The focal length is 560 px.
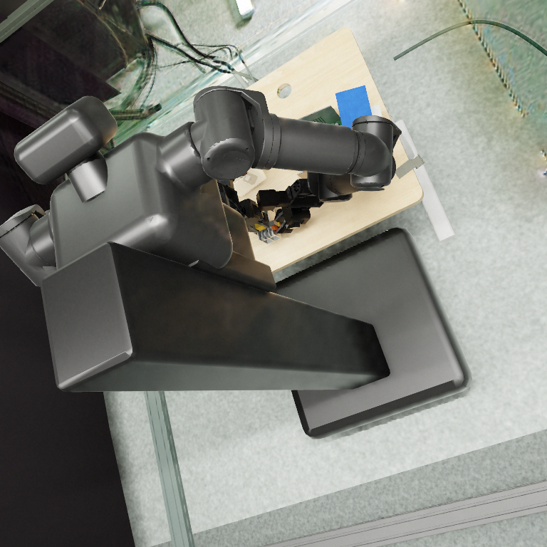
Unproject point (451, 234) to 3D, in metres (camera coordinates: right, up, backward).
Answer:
(0.620, 0.135, -1.936)

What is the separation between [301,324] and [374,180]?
40.3 cm

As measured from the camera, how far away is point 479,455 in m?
1.800

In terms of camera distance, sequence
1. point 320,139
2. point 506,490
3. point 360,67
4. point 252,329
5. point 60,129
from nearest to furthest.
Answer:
point 60,129, point 320,139, point 252,329, point 360,67, point 506,490

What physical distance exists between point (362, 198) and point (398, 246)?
37.5cm

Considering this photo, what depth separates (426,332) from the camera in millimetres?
1732

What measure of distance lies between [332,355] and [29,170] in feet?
2.645

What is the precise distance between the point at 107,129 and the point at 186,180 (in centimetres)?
14.8

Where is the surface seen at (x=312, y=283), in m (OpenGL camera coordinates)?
(0.135, -0.034, -1.943)

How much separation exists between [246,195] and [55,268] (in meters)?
0.751

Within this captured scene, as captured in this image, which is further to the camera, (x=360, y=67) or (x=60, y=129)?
(x=360, y=67)

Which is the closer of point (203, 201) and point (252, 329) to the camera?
point (203, 201)

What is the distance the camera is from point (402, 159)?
1475mm

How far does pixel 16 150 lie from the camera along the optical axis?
87.4 centimetres

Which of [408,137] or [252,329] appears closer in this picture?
[252,329]

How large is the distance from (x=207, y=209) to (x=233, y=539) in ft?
5.389

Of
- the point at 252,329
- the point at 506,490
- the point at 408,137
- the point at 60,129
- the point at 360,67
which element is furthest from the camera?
the point at 408,137

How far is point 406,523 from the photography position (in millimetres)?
1828

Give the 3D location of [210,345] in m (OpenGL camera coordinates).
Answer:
(-0.101, -0.115, -0.893)

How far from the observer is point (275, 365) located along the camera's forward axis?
1.077 m

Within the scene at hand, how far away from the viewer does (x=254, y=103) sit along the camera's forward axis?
914mm

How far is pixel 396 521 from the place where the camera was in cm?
184.9

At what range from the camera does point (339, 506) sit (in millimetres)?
1980
